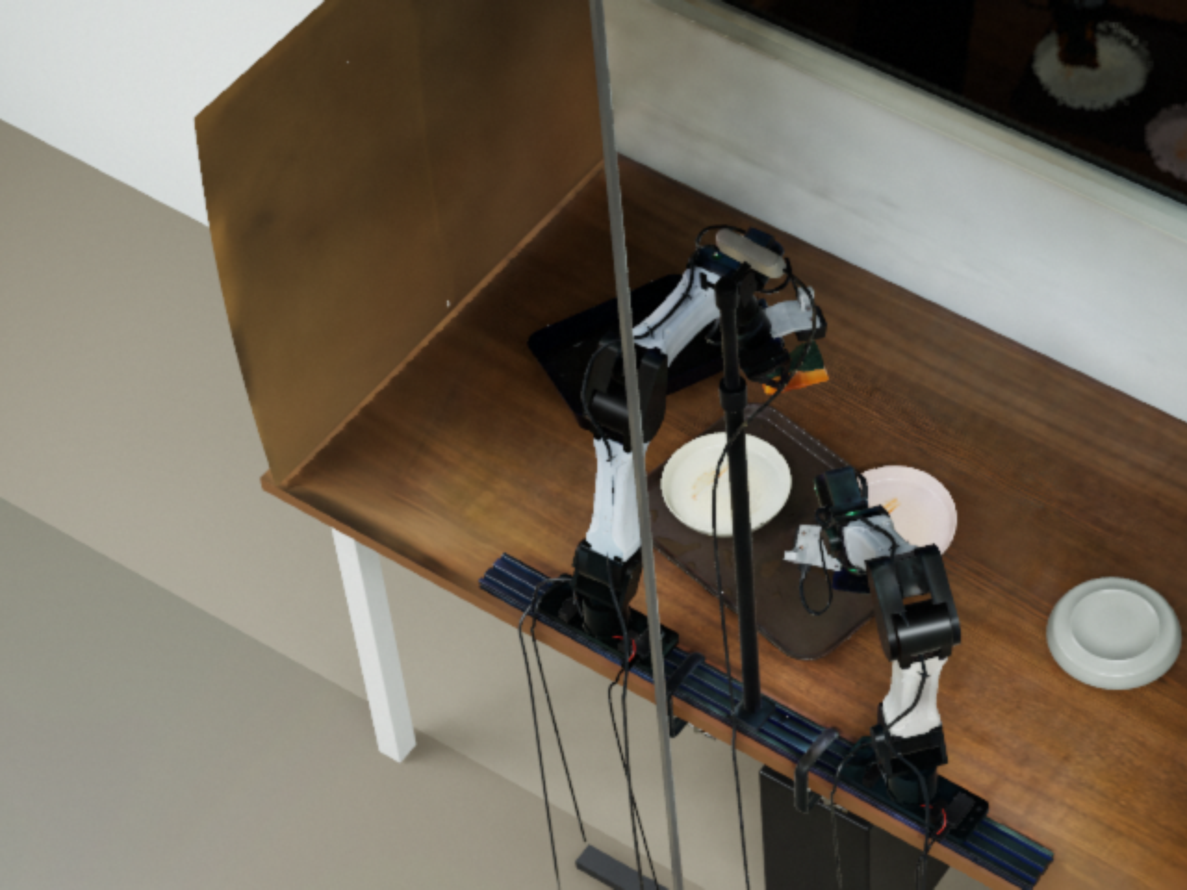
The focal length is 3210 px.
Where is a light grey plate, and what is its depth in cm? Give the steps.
Location: (1095, 625)
Endpoints: (1046, 633), (1181, 633)
Apparent size = 1181 - 1046 = 135 px
Physical size ≈ 18.3 cm
Distance from the camera = focal length · physical size / apparent size = 3210 · 18.3 / 135 = 435.1 cm
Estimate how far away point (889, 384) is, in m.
4.692
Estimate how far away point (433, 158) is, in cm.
459.7
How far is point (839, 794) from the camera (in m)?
4.240
